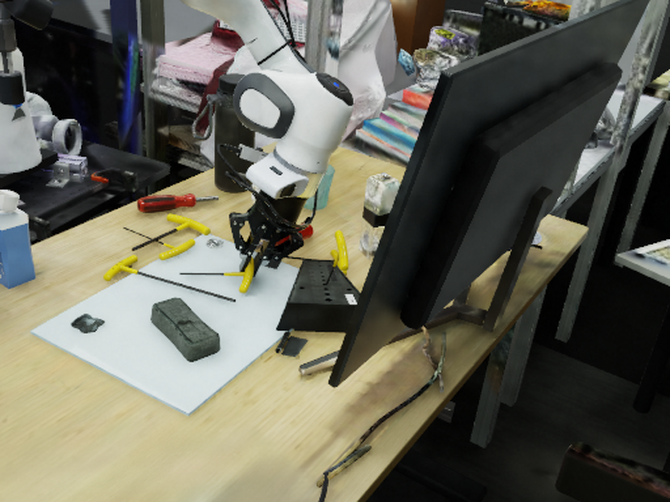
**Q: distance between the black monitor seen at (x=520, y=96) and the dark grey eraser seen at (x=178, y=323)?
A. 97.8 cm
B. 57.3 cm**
B

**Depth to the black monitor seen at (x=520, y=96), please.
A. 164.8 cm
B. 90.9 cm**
B

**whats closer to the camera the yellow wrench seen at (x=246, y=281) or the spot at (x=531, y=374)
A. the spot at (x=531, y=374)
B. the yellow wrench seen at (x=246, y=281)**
B

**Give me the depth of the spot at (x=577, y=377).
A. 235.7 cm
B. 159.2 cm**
A

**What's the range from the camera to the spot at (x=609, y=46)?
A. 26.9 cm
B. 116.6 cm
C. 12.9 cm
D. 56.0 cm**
B

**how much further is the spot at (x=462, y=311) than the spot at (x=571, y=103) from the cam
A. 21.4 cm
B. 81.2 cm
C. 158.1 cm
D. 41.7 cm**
A

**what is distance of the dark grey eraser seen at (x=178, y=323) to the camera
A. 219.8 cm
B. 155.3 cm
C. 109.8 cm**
C

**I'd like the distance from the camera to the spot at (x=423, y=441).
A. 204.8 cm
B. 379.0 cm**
A

